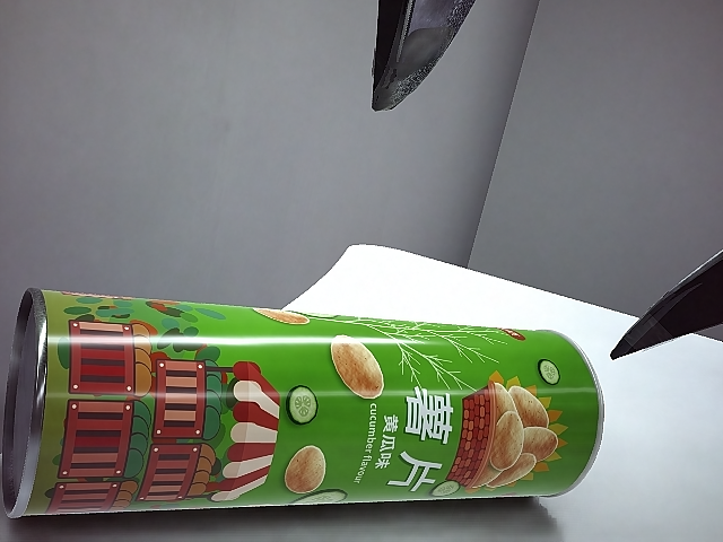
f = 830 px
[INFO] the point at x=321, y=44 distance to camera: 1356 mm
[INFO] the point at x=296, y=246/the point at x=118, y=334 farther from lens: the point at x=296, y=246
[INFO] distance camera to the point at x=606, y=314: 727 mm
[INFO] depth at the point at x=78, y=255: 877 mm
